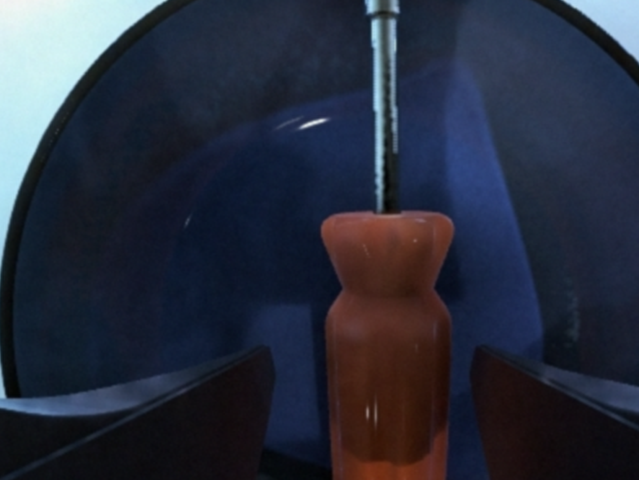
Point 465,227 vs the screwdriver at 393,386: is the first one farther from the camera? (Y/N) Y.
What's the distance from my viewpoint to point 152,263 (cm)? 14.0 cm.
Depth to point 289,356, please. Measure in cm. 14.7 cm.
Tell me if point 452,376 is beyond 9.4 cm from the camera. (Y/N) Y.
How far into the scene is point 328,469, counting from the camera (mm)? 139 mm.
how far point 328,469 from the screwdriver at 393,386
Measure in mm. 60 mm.
